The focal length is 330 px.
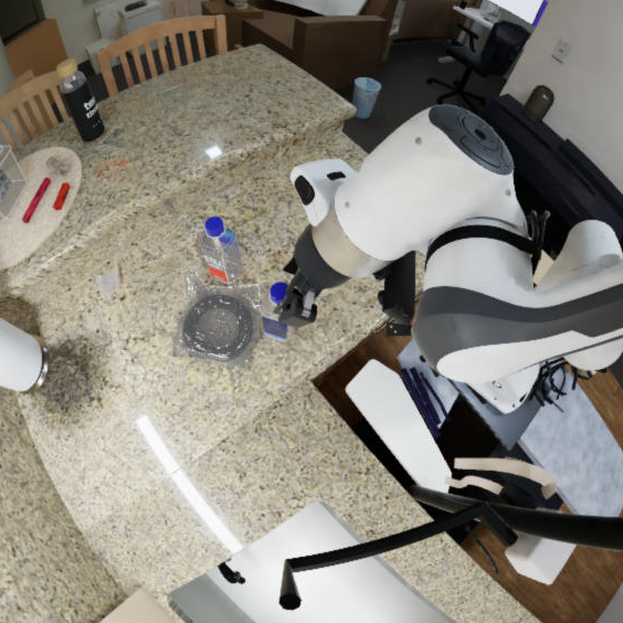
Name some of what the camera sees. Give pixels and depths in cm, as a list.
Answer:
- wooden chair (221, 45): 95.5 cm
- dark package (234, 319): 61.8 cm

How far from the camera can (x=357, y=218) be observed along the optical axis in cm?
25.8

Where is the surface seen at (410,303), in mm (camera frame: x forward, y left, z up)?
(349, -107, 8)

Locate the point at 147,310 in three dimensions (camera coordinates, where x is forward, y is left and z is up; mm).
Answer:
(640, 343, -4)

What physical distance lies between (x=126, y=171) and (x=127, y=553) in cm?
80.2

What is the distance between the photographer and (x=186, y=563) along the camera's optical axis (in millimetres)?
469

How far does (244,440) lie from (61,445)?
1.304ft

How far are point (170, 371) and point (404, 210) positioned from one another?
0.55m

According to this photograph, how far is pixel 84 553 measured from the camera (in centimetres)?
41.3

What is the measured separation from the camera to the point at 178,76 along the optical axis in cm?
78.2

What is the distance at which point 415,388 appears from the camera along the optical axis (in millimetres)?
655

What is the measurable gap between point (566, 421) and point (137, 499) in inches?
39.37

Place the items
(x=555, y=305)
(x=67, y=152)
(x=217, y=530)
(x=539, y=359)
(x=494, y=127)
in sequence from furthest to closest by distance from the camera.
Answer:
(x=494, y=127) > (x=67, y=152) > (x=217, y=530) > (x=539, y=359) > (x=555, y=305)

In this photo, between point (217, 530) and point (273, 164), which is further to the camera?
point (273, 164)

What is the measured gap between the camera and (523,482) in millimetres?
626

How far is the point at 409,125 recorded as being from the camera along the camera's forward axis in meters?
0.20

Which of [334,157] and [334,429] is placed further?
[334,157]

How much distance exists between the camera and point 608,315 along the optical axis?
149 mm
